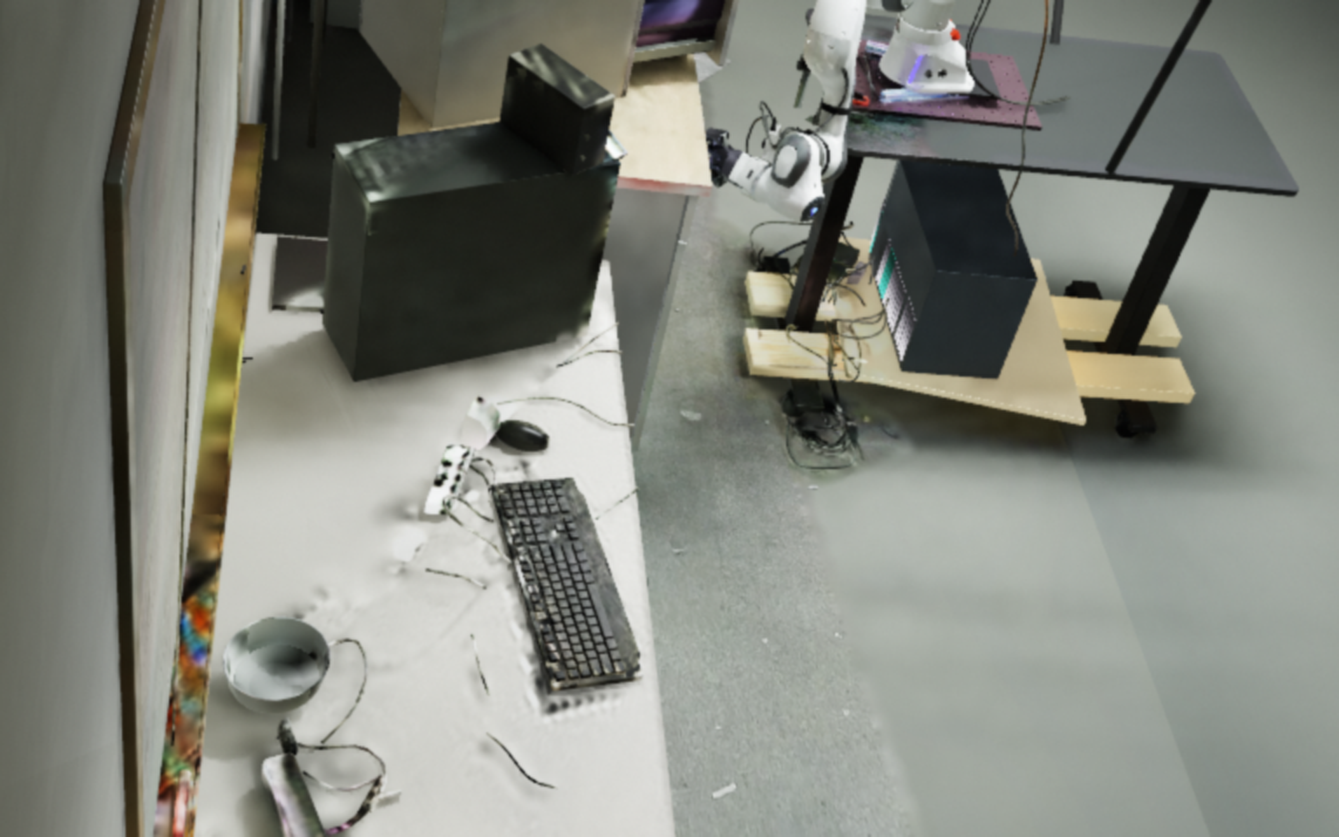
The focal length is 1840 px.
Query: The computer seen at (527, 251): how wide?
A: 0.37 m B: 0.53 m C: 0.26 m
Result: B
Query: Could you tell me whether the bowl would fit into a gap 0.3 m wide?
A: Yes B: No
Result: A
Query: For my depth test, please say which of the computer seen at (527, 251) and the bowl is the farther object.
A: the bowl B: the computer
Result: B
